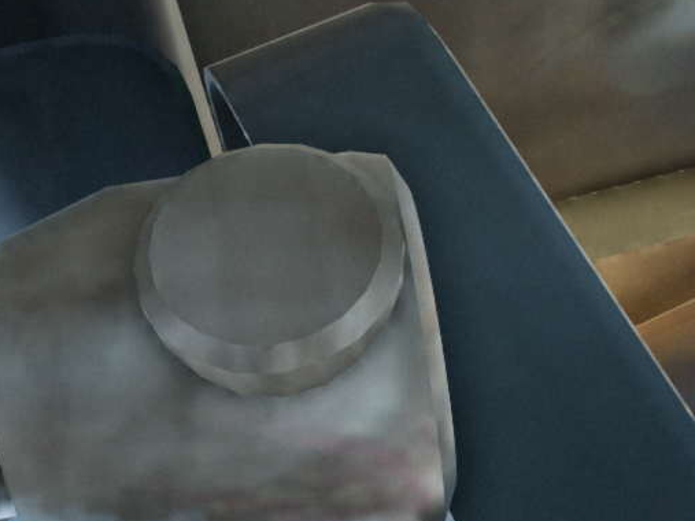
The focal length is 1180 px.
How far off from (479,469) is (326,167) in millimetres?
33

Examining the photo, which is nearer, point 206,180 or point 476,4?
point 206,180

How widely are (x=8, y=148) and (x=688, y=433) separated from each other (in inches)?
5.03

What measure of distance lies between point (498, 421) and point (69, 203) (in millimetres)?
127

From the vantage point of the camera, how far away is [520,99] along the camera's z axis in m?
0.218

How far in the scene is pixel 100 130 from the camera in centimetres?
18.6

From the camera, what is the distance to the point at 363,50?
4.20 inches

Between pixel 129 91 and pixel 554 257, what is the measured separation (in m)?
0.102

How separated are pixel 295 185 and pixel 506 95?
160mm

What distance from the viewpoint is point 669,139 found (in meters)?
0.243

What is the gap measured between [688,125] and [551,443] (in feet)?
0.554

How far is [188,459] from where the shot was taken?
2.35 inches

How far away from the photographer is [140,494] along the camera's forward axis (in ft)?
0.197

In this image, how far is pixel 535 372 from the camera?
0.293 ft

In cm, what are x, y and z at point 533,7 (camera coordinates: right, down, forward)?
(3.1, -4.2, 19.7)

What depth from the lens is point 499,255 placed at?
9.5cm

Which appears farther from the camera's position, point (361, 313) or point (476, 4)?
point (476, 4)

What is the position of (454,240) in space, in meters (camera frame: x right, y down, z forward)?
(0.009, -0.002, 0.096)

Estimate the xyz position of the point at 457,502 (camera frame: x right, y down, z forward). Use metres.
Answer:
(0.008, 0.017, 0.085)

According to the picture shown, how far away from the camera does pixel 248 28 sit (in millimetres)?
185
